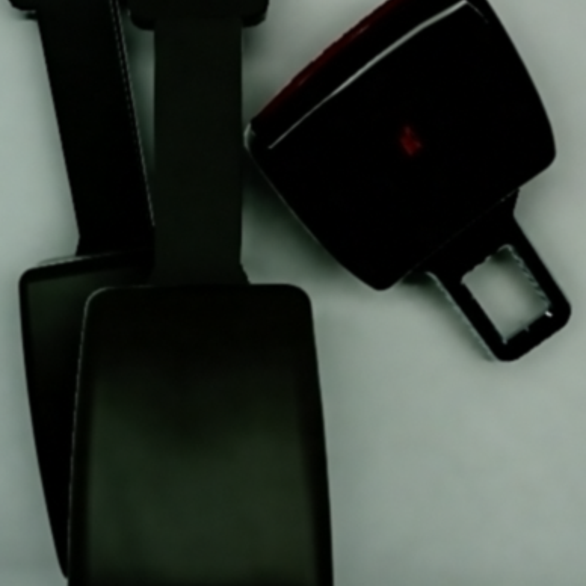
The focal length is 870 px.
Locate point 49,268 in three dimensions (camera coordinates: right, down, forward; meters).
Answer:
(-0.053, -0.005, 0.186)

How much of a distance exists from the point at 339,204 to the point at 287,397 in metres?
0.04

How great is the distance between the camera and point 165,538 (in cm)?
15.4

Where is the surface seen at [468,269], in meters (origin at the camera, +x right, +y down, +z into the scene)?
(0.039, -0.005, 0.202)

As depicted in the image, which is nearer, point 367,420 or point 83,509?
point 83,509

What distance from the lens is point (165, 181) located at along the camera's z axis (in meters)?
0.17

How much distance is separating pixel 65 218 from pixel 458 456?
11.6cm

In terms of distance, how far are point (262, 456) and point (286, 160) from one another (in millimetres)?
57

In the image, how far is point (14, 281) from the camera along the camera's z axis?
20.7 centimetres

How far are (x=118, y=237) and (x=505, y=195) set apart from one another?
0.08 metres

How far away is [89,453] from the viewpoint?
0.513ft

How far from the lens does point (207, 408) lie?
6.25 inches

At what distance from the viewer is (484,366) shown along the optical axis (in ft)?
0.72

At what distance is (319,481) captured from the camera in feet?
0.52

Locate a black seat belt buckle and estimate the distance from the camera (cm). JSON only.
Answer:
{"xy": [233, 574], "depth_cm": 15.3}

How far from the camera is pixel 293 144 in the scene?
6.71 inches
